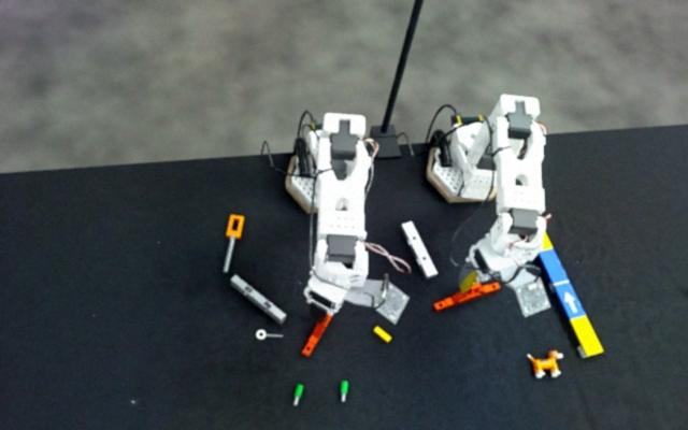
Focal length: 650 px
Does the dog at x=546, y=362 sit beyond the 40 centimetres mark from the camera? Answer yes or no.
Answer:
Yes.
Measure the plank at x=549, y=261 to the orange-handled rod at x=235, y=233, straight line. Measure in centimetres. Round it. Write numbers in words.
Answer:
Forty-nine centimetres.
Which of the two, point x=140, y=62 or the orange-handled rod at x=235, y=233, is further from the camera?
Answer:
Point x=140, y=62.
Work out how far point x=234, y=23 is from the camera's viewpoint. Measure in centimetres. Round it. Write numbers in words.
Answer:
Two hundred twenty-four centimetres.
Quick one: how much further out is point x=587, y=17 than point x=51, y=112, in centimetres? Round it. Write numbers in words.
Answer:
Forty-nine centimetres.
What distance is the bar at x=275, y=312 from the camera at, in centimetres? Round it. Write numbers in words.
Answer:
Ninety-two centimetres.
